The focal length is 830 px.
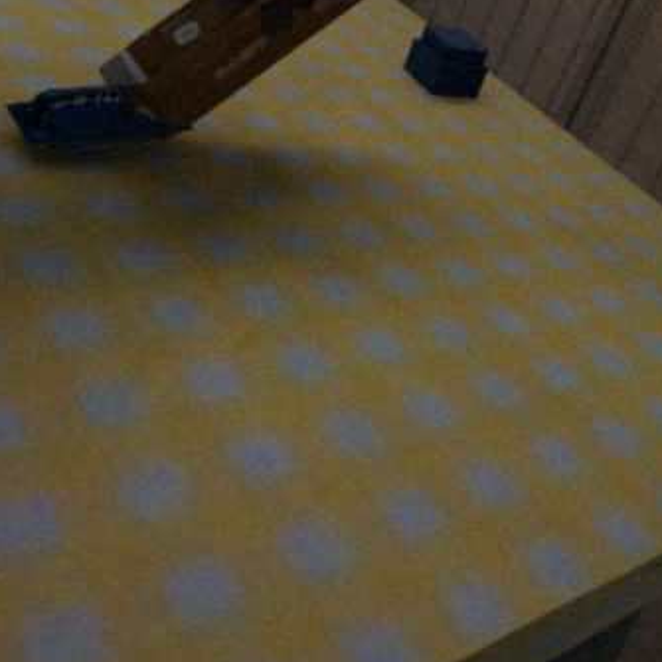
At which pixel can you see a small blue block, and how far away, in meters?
(429, 56), 0.867 meters

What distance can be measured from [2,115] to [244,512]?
1.202 feet

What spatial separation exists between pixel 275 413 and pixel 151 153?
0.26 meters

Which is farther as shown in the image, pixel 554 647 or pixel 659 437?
pixel 659 437

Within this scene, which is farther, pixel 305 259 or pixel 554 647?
pixel 305 259

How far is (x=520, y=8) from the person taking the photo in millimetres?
1334

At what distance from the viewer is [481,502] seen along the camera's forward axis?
0.45 metres

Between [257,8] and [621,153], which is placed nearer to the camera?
[257,8]

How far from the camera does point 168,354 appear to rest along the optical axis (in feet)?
1.53

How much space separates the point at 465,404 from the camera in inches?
19.84

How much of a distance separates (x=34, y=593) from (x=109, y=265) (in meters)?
0.21

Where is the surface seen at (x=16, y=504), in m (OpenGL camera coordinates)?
(-0.132, -0.072, -0.376)

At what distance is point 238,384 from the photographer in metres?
0.47

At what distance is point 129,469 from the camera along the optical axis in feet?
1.33

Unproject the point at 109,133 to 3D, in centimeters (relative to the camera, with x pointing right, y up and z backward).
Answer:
(-15.2, 13.7, -57.8)

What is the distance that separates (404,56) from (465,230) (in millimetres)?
367

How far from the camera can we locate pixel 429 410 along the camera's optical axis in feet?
1.61

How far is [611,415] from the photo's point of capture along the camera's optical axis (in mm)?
535
